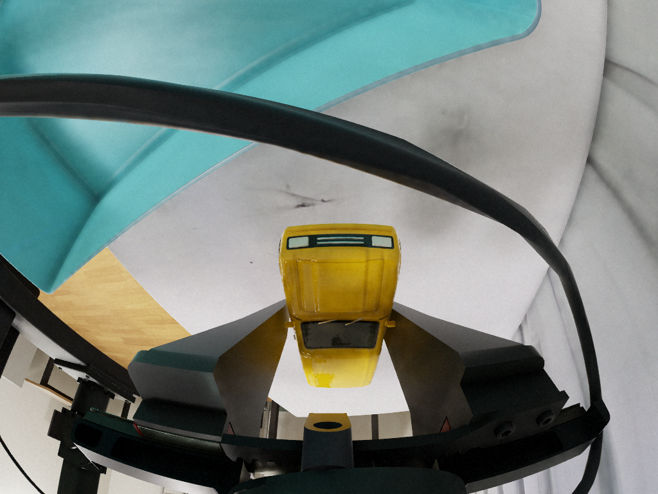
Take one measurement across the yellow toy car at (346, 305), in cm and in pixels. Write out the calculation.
True size ≈ 4.0 cm
Endpoints: (287, 305), (392, 305)
Apparent size = 392 - 287 = 105 px
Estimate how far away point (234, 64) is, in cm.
15.6
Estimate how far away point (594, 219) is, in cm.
19.4
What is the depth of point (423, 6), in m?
0.11
